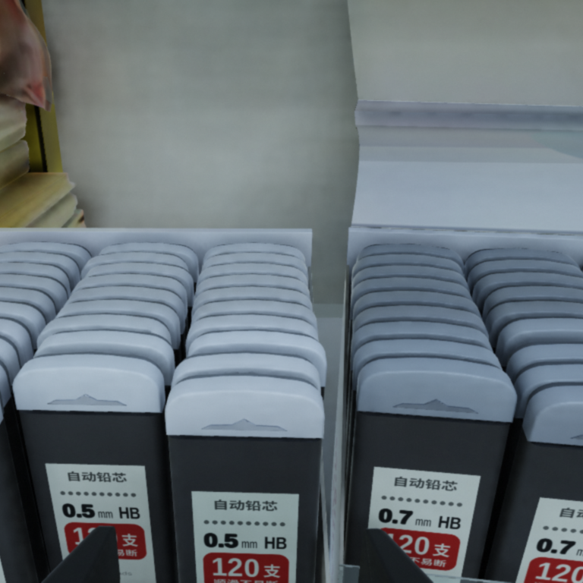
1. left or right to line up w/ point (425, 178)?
right
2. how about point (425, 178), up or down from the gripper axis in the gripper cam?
up
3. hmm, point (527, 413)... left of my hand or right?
right
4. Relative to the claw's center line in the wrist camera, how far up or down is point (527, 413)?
0.6 cm up
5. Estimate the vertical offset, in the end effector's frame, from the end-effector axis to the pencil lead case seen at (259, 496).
1.4 cm down
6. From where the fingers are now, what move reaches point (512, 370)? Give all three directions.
6.2 cm right / 0.9 cm up / 4.7 cm forward
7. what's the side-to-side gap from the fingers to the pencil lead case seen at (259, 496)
0.4 cm right
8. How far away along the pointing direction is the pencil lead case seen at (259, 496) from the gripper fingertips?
3.0 cm
